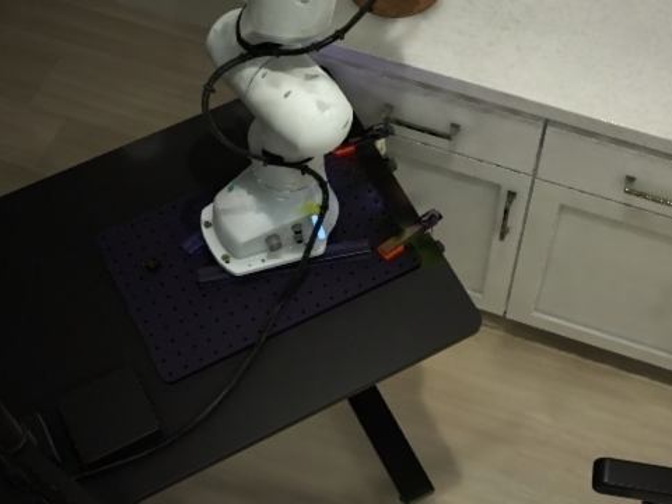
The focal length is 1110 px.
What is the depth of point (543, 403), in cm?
261.5
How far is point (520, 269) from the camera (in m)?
2.392
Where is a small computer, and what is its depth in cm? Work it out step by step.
Position in the image: (114, 424)
Edge pixels: (71, 435), (146, 400)
Span in the image = √((146 - 71)² + (435 - 400)²) = 83 px
True span ≈ 11.9 cm
Distance from the camera = focal length × true span / span in the image = 1110 × 11.9 / 83 = 159.1 cm
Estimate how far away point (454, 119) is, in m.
2.028
